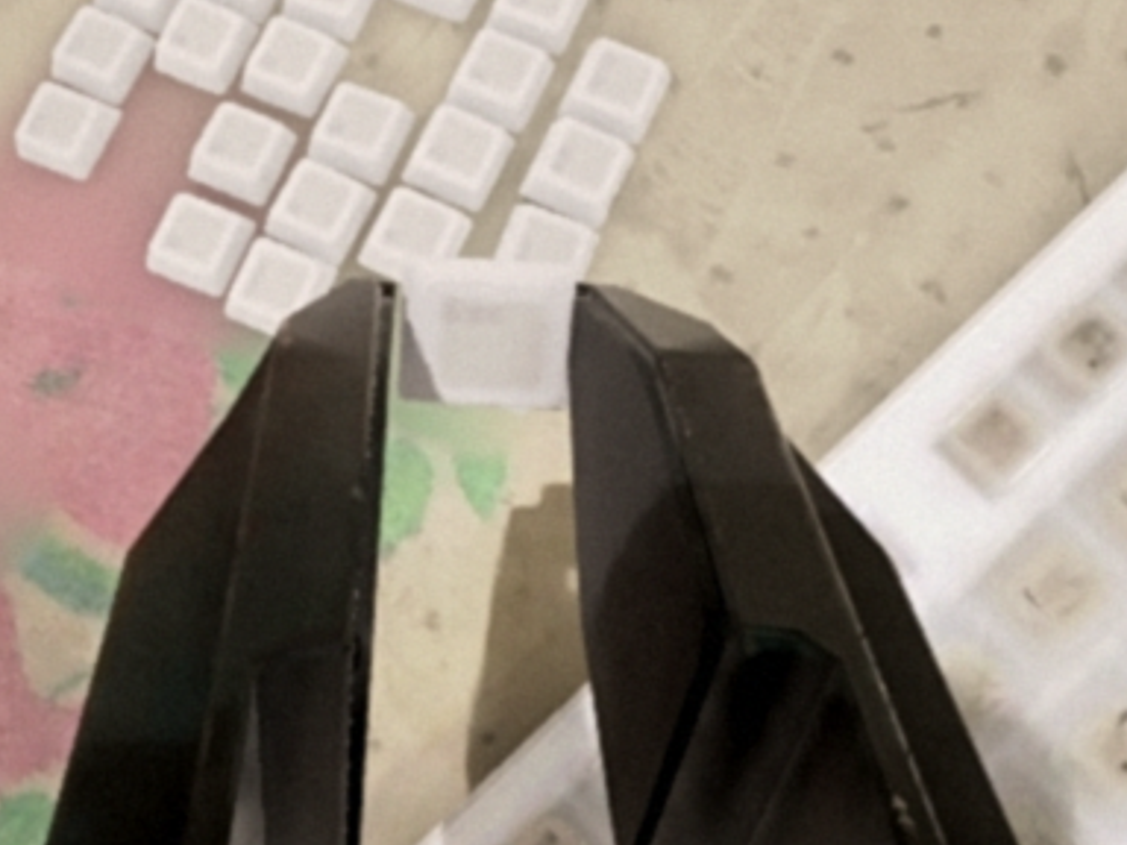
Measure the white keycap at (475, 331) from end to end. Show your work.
Physical size ≈ 1.7 cm
Opposite edges: (399, 327), (569, 337)
Size in pixels = √((569 − 399)² + (337 − 327)²) = 170 px
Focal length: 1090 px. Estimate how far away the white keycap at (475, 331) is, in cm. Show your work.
Distance from the camera = focal length × physical size ÷ size in pixels = 1090 × 1.7 ÷ 170 = 10.9 cm
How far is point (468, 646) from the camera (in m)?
0.178
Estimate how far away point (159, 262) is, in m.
0.199
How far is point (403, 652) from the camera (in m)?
0.179
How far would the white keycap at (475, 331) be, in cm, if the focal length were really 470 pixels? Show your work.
Distance from the camera = focal length × physical size ÷ size in pixels = 470 × 1.7 ÷ 170 = 4.7 cm
